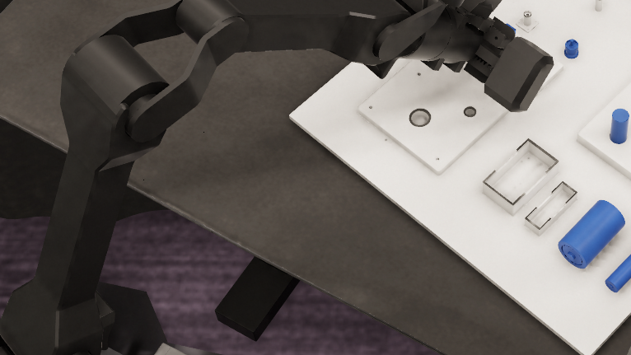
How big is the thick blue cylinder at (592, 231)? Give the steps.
Physical size ≈ 6.6 cm
Edge pixels: (567, 260), (616, 207)
Size in the image = √((616 − 567)² + (260 − 207)²) = 72 px
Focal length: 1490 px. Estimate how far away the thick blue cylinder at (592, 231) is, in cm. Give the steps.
Depth = focal length × physical size ÷ size in the image = 1490 × 6.6 ÷ 72 = 136.6 cm
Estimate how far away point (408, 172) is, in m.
1.44
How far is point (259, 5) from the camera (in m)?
1.15
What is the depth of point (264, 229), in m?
1.41
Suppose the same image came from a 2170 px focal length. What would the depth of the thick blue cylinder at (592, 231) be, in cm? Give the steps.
Depth = focal length × physical size ÷ size in the image = 2170 × 6.6 ÷ 72 = 198.9 cm
